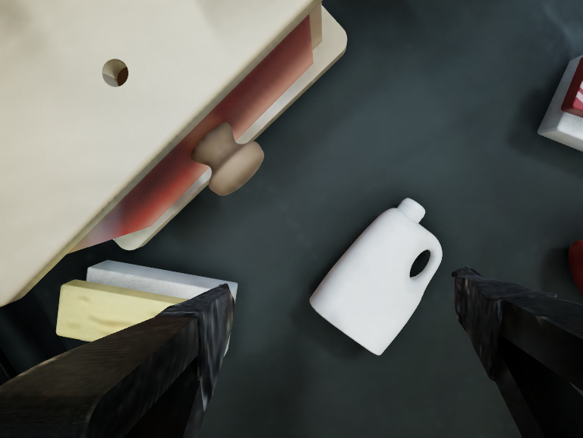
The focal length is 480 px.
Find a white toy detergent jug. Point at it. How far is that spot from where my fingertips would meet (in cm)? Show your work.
Where the fingertips would meet: at (339, 285), depth ≈ 14.3 cm
White toy detergent jug: at (376, 274), depth ≈ 21.5 cm
Ahead = object depth - fingertip depth = 21.5 - 14.3 = 7.2 cm
Right of the fingertips ≈ 2.4 cm
Down from the fingertips ≈ 0.5 cm
Distance = √(ahead² + right² + down²) = √(7.2² + 2.4² + 0.5²) = 7.6 cm
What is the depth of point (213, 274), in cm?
24.7
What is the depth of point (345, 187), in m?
0.238
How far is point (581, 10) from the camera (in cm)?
22.2
